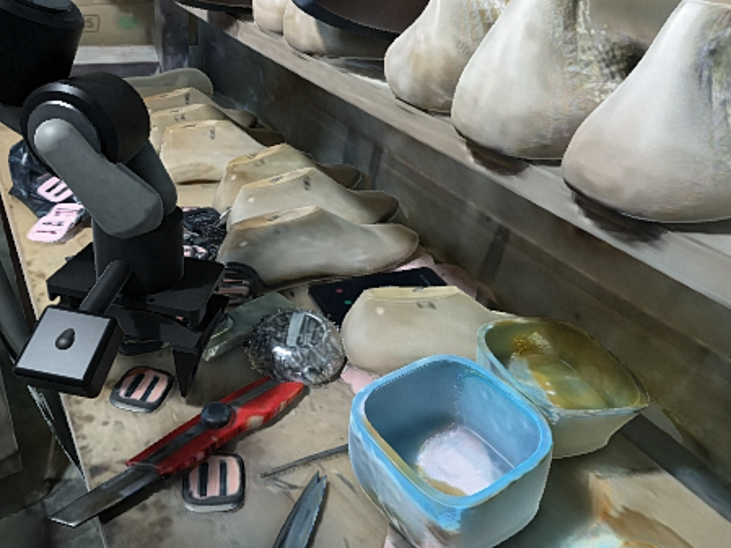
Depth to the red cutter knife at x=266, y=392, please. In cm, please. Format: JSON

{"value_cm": 41.5}

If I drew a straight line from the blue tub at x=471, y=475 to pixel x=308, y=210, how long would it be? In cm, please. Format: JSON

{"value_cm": 28.3}

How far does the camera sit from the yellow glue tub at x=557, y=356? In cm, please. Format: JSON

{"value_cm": 47.5}

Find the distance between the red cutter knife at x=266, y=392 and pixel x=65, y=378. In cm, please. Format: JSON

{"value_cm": 17.4}

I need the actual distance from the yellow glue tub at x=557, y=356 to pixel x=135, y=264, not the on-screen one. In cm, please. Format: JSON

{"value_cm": 35.1}

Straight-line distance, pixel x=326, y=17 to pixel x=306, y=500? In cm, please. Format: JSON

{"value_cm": 30.0}

